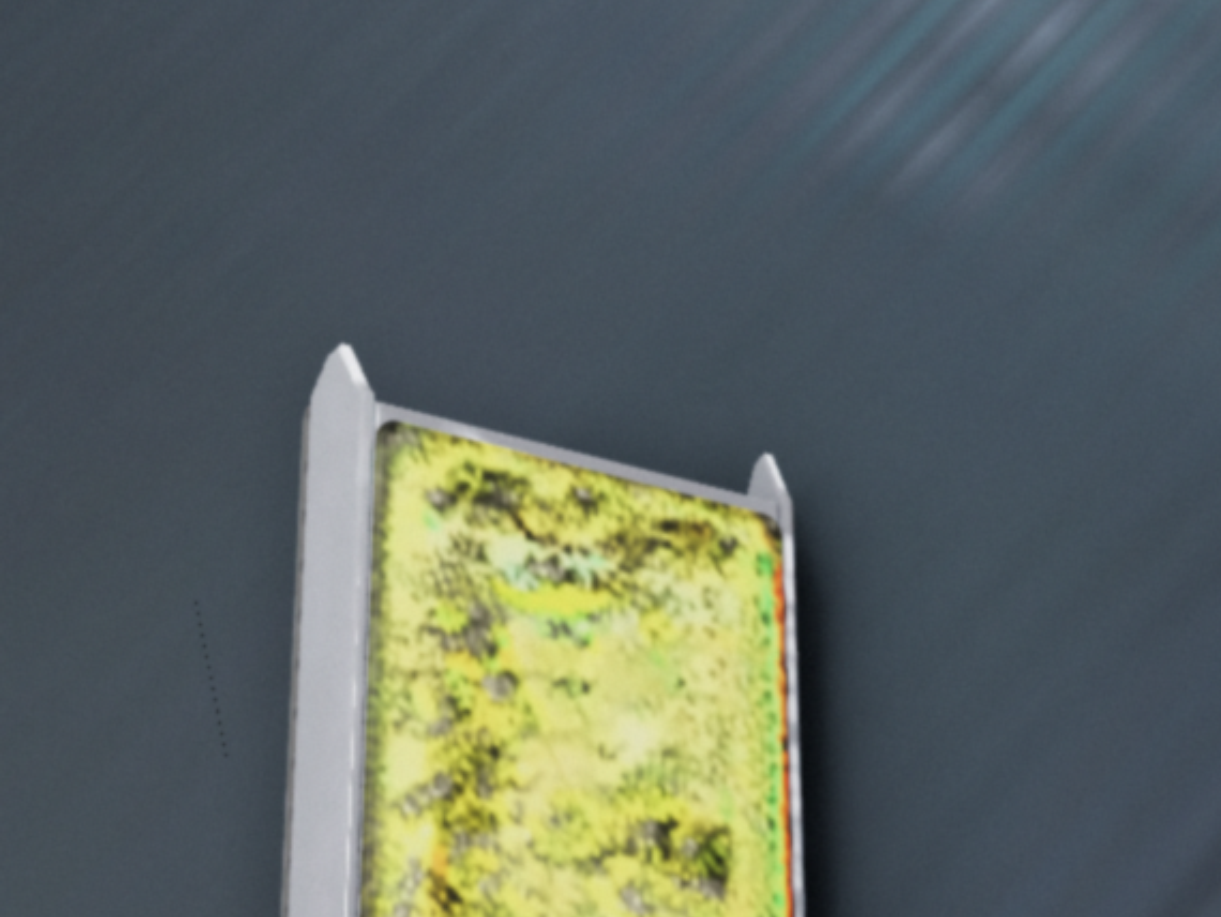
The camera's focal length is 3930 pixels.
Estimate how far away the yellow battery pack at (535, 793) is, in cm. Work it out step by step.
True size ~ 5.8 cm
Opposite edges: (287, 793), (800, 793)
Size in the image = 800 - 287 = 513 px
Depth = focal length * true size / size in the image = 3930 * 5.8 / 513 = 44.4 cm
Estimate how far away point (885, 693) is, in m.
0.462
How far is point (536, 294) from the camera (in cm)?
49.2
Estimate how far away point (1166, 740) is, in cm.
45.8
